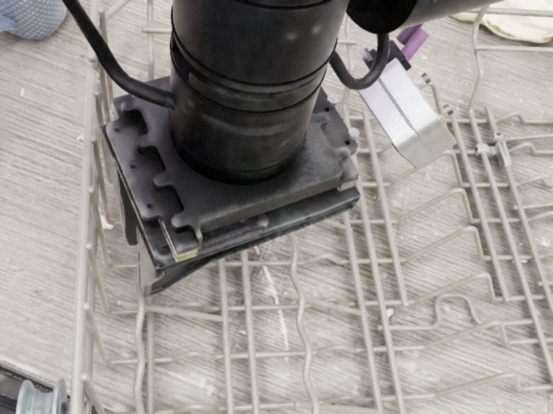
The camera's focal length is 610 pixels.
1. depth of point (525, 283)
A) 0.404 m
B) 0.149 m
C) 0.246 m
A
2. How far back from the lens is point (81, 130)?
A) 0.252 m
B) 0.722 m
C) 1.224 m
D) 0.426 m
D
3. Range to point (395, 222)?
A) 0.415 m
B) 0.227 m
A
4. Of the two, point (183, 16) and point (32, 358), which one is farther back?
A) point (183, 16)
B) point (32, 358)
B
